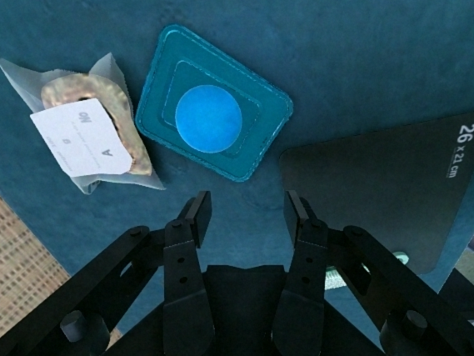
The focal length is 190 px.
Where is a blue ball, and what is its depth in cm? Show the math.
Location: (221, 117)
Endpoints: (208, 85), (208, 152)
Apparent size = 152 − 85 = 67 px
Actual size ≈ 5.8 cm
Depth = focal length × actual size / apparent size = 190 × 5.8 / 67 = 16.4 cm
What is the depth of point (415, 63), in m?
0.194
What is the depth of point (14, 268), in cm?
43.9
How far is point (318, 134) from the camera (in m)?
0.227
